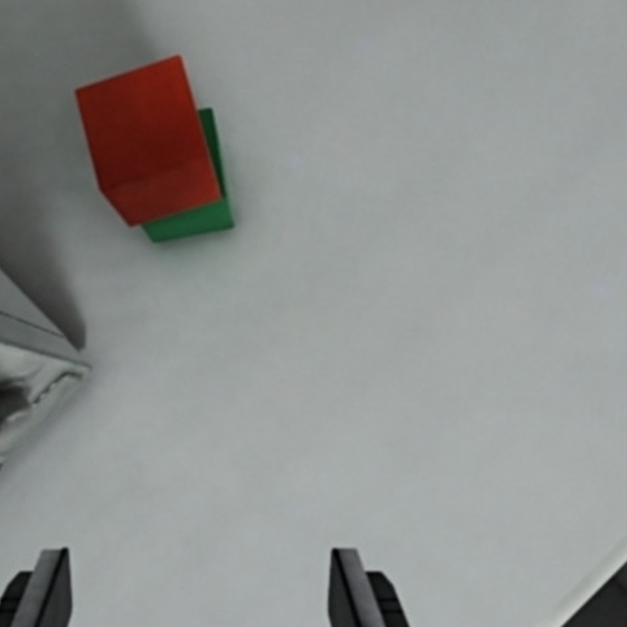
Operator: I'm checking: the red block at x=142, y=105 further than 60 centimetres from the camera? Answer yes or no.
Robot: No
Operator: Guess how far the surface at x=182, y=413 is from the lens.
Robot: 32.9 centimetres
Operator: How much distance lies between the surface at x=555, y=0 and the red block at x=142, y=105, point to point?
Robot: 25.7 centimetres
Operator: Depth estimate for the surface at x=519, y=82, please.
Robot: 37.4 centimetres
